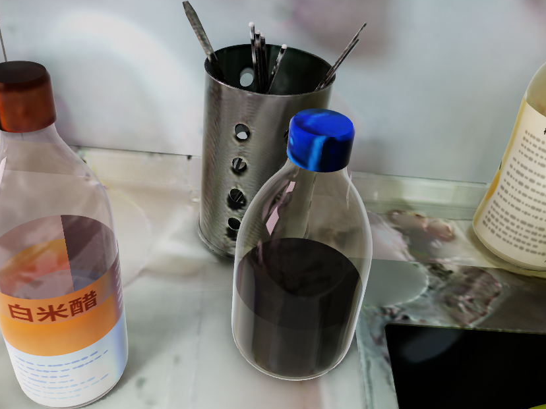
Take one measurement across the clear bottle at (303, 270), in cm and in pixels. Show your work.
Real span: about 8.4 cm
Endpoints: (234, 261), (367, 279)
Apparent span = sqrt((367 - 234)^2 + (279 - 261)^2) = 134 px
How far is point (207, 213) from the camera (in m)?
0.448
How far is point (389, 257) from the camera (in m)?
0.477
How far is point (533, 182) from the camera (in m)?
0.439
